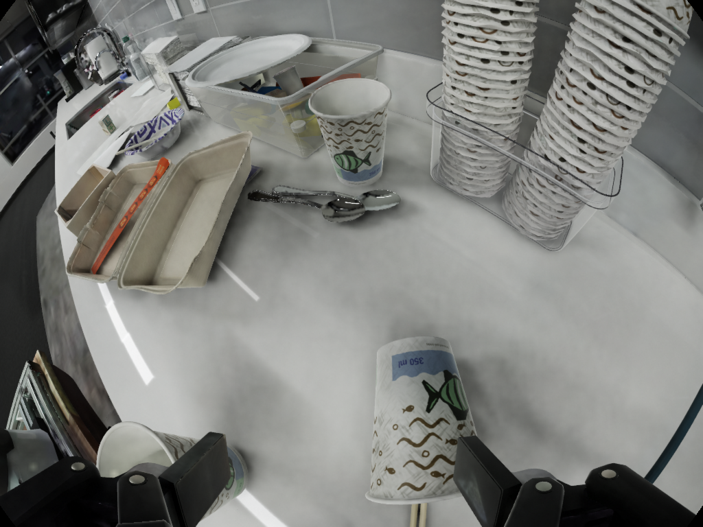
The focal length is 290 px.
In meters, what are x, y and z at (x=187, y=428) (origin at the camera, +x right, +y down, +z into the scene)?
(-0.167, 0.167, 0.233)

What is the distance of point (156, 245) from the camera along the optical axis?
339mm

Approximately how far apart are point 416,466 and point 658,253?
1.425 feet

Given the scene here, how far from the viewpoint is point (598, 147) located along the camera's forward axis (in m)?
0.16

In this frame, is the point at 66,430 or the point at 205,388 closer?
the point at 205,388

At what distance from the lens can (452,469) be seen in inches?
5.40

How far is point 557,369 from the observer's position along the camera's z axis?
0.729 ft

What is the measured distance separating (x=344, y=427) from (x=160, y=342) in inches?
8.95

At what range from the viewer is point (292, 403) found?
0.791 ft

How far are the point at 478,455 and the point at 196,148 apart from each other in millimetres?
578

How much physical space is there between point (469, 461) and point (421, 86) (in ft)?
1.43

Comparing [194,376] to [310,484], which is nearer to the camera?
[310,484]

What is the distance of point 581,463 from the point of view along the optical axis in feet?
0.56

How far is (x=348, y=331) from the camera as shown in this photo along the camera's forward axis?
0.27 metres

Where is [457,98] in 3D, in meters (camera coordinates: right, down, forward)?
(0.101, -0.158, 0.238)

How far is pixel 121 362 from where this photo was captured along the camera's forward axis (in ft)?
0.90

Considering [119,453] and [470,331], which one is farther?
[470,331]
